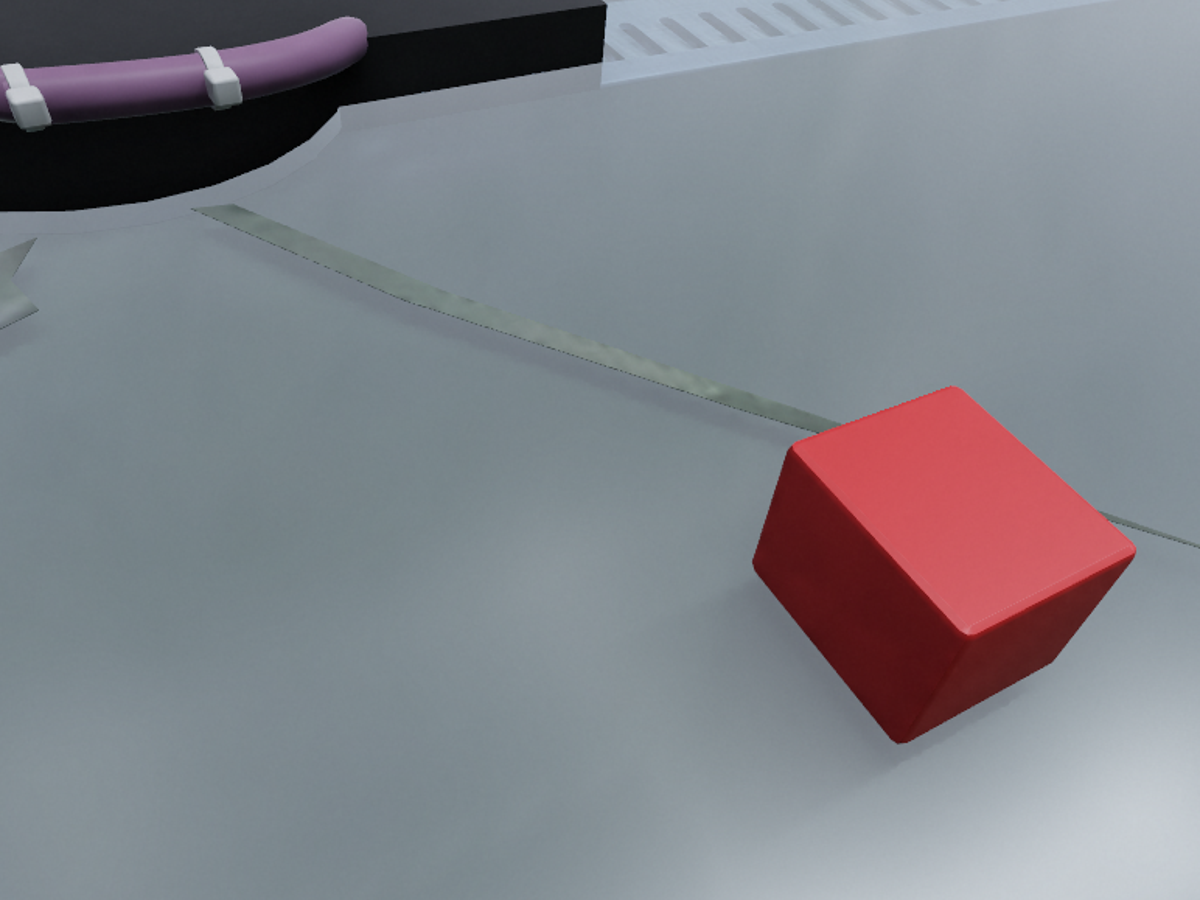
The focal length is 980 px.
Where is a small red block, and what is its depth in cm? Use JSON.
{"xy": [877, 518], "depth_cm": 9.3}
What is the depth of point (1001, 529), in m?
0.094
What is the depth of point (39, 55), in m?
0.150
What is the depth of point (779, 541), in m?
0.105
